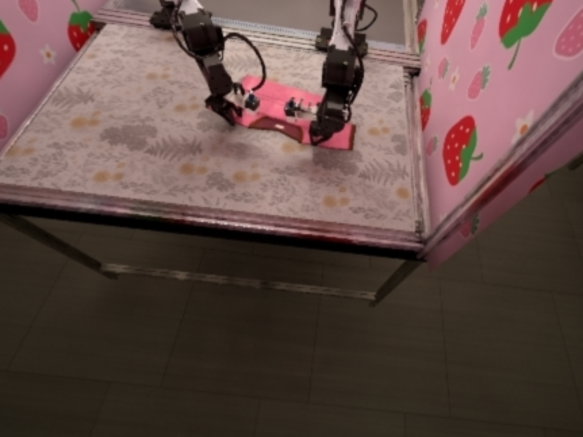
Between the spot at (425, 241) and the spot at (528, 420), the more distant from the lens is the spot at (528, 420).
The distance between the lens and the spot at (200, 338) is 141 cm.
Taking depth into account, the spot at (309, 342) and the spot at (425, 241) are 83 cm apart.
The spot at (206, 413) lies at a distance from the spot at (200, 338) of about 28 cm.
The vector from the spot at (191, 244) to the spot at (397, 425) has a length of 123 cm.
